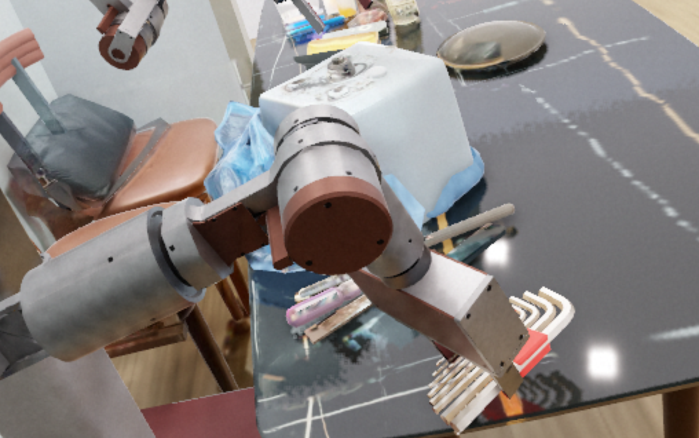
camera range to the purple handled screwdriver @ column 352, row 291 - 87.4 cm
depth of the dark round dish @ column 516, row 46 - 130.9 cm
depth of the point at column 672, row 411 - 109.1 cm
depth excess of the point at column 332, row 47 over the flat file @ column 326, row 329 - 70.9 cm
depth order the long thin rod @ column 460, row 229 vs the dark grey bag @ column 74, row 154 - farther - The dark grey bag
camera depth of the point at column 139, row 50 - 115.8 cm
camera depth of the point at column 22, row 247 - 95.5 cm
